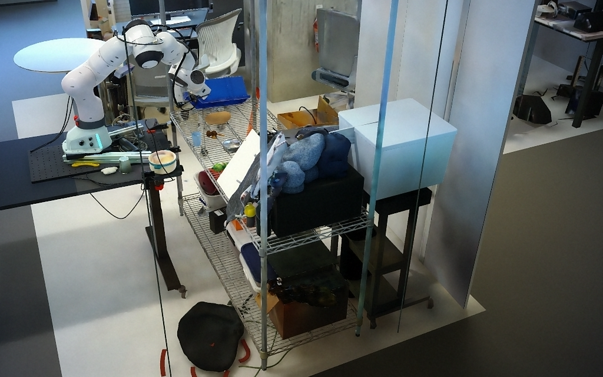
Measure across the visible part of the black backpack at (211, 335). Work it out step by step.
Actual span: about 31.0 cm
Opposite edges: (178, 325), (237, 344)
Apparent span = sqrt((237 - 178)^2 + (344 - 325)^2) = 62 px
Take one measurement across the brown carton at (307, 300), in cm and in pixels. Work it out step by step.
Actual span: about 27.1 cm
Opposite edges: (301, 272), (315, 329)
Apparent span = sqrt((315 - 301)^2 + (329 - 272)^2) = 59 px
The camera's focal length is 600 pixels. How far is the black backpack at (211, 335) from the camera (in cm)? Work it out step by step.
Distance from the camera = focal length * actual span / apparent span = 600 * 31.0 / 62 = 300.0 cm
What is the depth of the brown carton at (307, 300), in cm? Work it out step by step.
Distance from the camera = focal length * actual span / apparent span = 600 * 27.1 / 59 = 275.6 cm
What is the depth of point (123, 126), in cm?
316.1
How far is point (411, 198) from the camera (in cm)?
264.5
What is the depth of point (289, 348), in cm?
276.6
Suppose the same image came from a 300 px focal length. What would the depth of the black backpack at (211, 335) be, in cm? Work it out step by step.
Distance from the camera = focal length * actual span / apparent span = 300 * 31.0 / 62 = 150.0 cm
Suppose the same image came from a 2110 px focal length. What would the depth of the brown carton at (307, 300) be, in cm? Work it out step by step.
Distance from the camera = focal length * actual span / apparent span = 2110 * 27.1 / 59 = 969.2 cm
